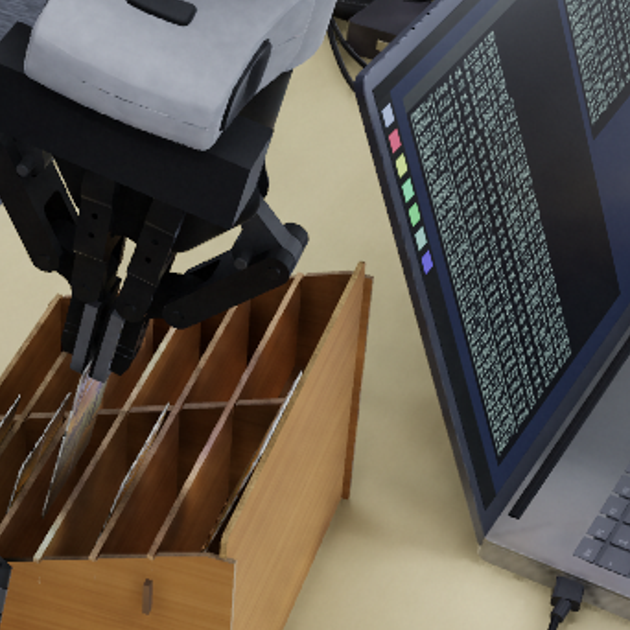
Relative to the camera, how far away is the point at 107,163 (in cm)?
65.5

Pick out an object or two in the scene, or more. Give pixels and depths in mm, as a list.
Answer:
- card (87, 402): 834 mm

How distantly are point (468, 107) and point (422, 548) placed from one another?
8.36 inches

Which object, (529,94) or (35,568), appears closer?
(35,568)

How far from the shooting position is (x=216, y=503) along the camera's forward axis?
878 millimetres

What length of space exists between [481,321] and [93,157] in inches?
13.76

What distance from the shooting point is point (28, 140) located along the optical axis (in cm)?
65.9

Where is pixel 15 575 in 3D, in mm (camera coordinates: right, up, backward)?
(-120, -104, -821)

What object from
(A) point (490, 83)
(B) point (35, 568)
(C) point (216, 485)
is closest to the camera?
(B) point (35, 568)

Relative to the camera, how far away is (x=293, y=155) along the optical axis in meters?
1.253

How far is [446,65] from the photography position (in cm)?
93.2

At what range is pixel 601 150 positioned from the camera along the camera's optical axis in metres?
1.077

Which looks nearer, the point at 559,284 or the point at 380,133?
the point at 380,133

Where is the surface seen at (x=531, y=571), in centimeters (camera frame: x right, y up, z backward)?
(10.3, -12.2, -97.3)

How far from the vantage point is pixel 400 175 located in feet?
2.949

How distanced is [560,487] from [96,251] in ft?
1.114

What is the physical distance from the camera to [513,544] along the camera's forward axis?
97.4cm

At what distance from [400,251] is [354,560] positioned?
6.43 inches
